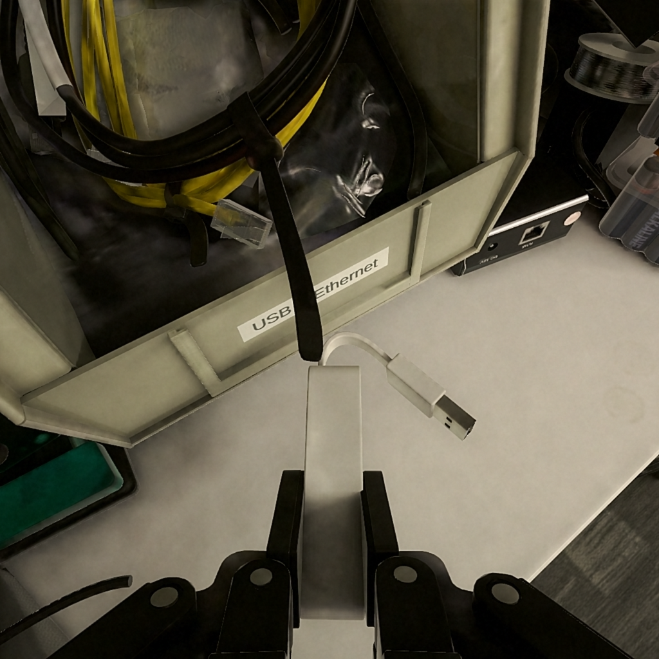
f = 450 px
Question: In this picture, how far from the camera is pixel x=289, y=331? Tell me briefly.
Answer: I'd estimate 18.7 cm.

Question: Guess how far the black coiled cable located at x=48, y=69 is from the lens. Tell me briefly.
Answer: 16.8 cm.

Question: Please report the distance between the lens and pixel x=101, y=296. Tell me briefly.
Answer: That's 18.4 cm.

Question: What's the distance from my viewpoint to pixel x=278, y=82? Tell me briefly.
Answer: Roughly 15.3 cm from the viewpoint.

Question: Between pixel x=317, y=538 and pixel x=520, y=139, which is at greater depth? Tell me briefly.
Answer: Pixel x=520, y=139 lies farther out.

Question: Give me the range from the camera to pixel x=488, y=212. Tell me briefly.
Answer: It's 20.7 cm away.

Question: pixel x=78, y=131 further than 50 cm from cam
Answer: No

